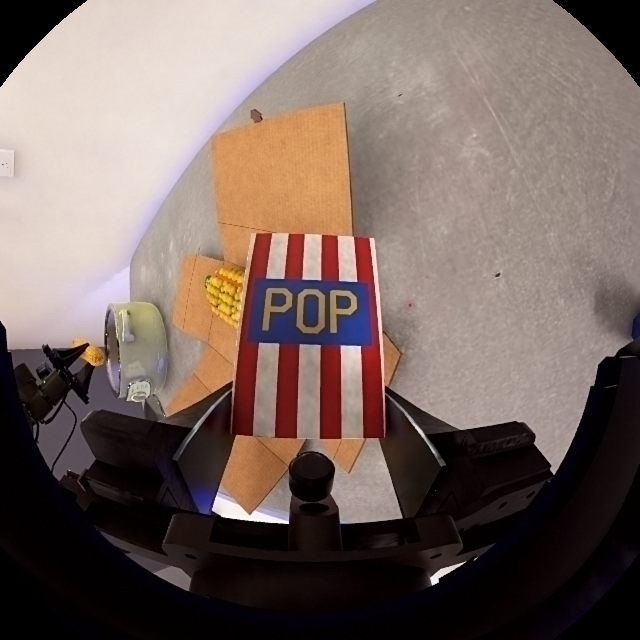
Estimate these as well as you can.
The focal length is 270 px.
The striped container seen at (290,388) and the cob seen at (229,276): distance?
Options: 13.2 cm | 28.0 cm
-> 28.0 cm
Answer this for the image: the electric pot seen at (139,358) closer to the camera than the cob seen at (229,276)?
Options: No | Yes
-> No
How far away from the viewer does the striped container seen at (290,388) sit?
Options: 5.8 cm | 1.7 cm | 10.6 cm | 3.1 cm
-> 10.6 cm
how far apart the electric pot seen at (139,358) and the spot at pixel (42,197)
Options: 56.7 cm | 121.1 cm
-> 56.7 cm
If you measured from the camera, would the spot at pixel (593,297) or the spot at pixel (42,197) be closer?
Options: the spot at pixel (42,197) | the spot at pixel (593,297)
-> the spot at pixel (593,297)
am i right that the spot at pixel (329,121) is further from camera than the spot at pixel (394,43)
Options: No | Yes
-> No
For the spot at pixel (502,205) and the spot at pixel (246,107), which is farther from the camera?
Options: the spot at pixel (246,107) | the spot at pixel (502,205)
-> the spot at pixel (246,107)
What distance is the spot at pixel (572,390) from the camera at?
Options: 9.1 cm | 15.6 cm | 3.1 cm | 5.3 cm
-> 15.6 cm
